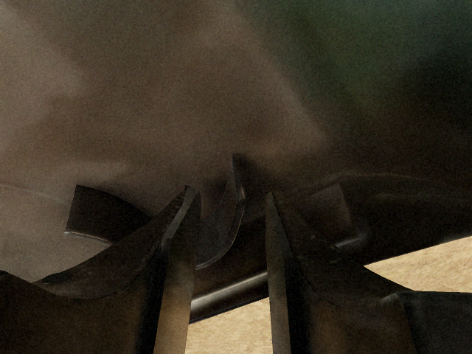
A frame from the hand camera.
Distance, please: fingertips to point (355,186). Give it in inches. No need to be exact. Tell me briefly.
Distance from the claw tips to point (355,186) is estimated at 2 in.

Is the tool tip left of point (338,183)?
Yes

